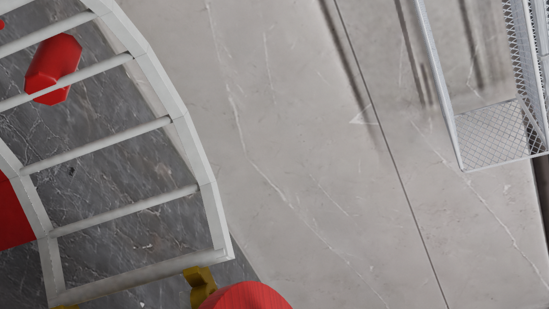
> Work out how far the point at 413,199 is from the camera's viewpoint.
29.0 inches
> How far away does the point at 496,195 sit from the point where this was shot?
28.7 inches
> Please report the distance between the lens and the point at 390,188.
28.5 inches
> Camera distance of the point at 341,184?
28.4 inches
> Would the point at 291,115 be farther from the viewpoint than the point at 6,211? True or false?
True
